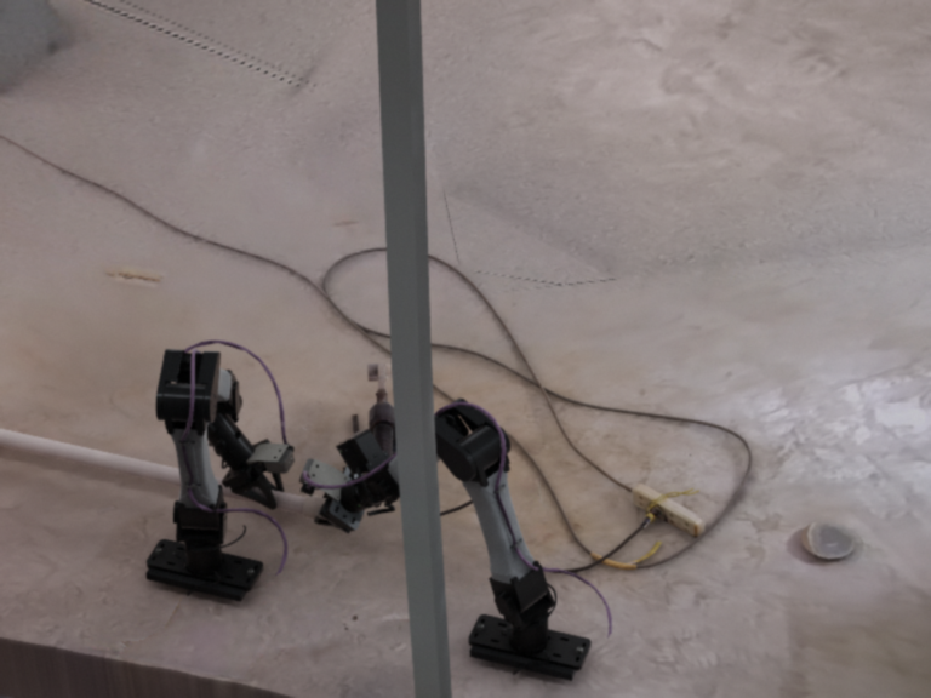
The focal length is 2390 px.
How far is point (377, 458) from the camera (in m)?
4.107
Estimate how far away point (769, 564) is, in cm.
422.2
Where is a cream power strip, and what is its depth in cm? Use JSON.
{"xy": [684, 516], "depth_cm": 427.0}
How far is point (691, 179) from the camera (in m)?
5.190
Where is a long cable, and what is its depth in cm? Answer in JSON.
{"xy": [570, 400], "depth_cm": 458.4}
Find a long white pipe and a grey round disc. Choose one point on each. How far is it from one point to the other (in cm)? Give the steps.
Long white pipe: at (124, 462), depth ≈ 437.3 cm
Grey round disc: at (839, 539), depth ≈ 425.5 cm
Gap in the image plane ≈ 129.6 cm
Depth gap = 437.3 - 425.5 = 11.8 cm
Distance = sqrt(gap in the image plane^2 + depth gap^2) = sqrt(129.6^2 + 11.8^2) = 130.1 cm
